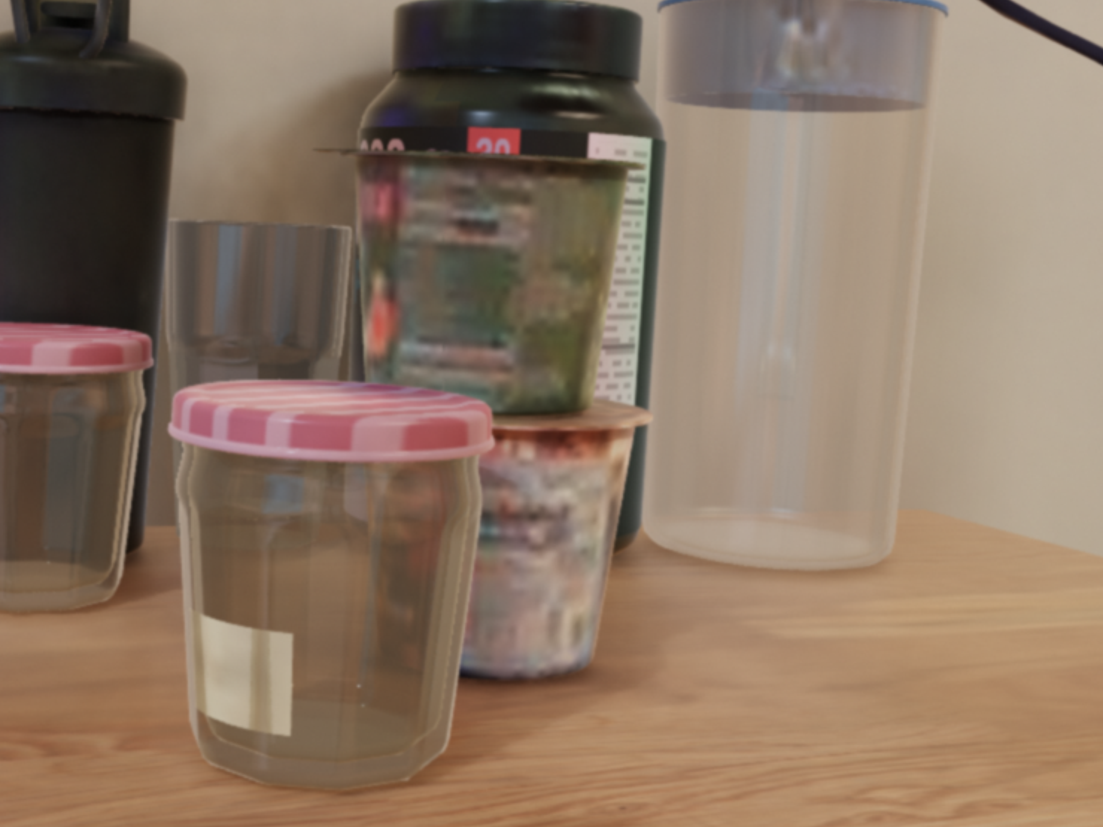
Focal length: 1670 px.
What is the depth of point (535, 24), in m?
0.67
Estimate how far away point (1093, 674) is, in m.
0.56
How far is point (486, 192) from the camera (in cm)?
49.2
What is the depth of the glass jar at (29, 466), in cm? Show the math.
Real size ≈ 8.2 cm
Edge pixels: (25, 610), (32, 374)
Size in pixels = √((32 - 25)² + (610 - 374)²) = 236 px
Depth = focal length × real size / size in pixels = 1670 × 8.2 / 236 = 58.0 cm
